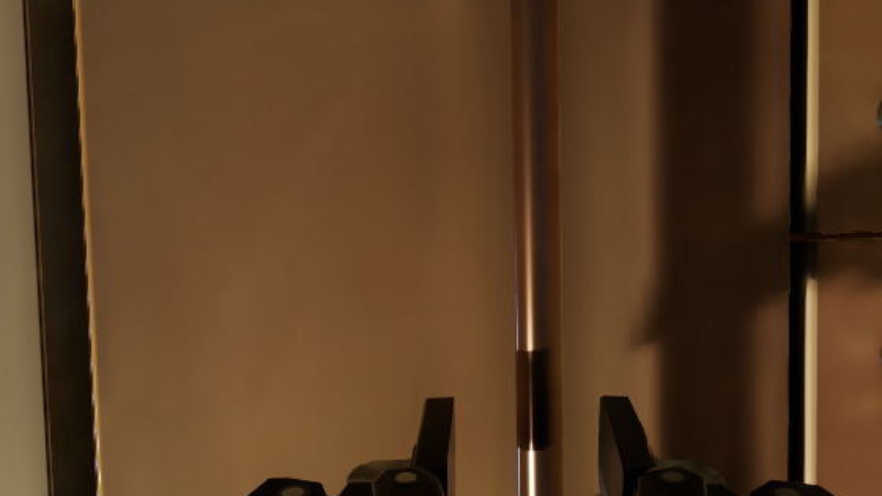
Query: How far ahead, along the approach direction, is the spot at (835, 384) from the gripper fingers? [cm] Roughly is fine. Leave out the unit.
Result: 8
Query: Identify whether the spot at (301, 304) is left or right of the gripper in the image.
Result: left
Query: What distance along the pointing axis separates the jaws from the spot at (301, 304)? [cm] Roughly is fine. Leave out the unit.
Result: 2
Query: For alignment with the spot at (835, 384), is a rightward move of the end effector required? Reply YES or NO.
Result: YES.
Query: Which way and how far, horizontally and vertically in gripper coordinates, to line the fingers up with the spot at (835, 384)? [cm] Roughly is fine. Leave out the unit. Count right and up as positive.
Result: (10, -2)
